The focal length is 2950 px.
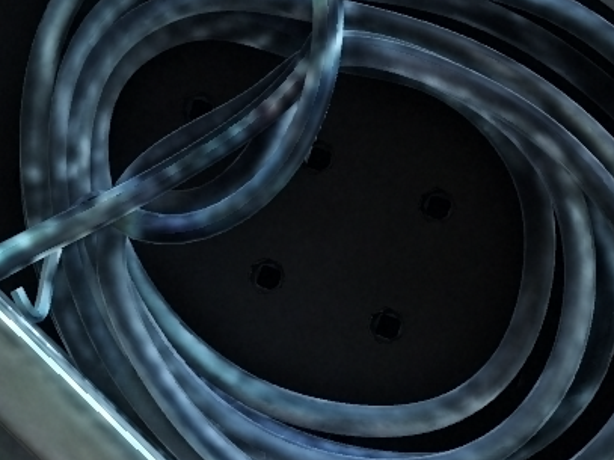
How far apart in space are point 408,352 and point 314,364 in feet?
0.060

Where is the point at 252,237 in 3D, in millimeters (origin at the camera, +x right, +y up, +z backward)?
(-11, -1, -575)

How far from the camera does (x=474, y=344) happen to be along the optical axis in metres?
0.570

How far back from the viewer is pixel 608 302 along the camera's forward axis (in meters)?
0.559

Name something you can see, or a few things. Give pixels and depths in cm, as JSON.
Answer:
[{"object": "coiled grey cable", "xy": [531, 134], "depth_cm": 55.4}]

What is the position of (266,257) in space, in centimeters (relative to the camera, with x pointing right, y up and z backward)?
(-0.8, -0.5, -57.5)

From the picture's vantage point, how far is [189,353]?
1.854 feet

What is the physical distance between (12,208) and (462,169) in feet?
0.291

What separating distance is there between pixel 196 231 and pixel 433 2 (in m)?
0.066

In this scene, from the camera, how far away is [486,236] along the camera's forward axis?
1.876 ft

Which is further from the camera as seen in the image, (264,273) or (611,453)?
(264,273)

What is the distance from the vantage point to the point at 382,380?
1.872ft

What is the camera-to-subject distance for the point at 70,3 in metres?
0.570

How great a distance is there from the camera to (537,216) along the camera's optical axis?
0.562m

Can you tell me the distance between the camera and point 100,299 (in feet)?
1.841
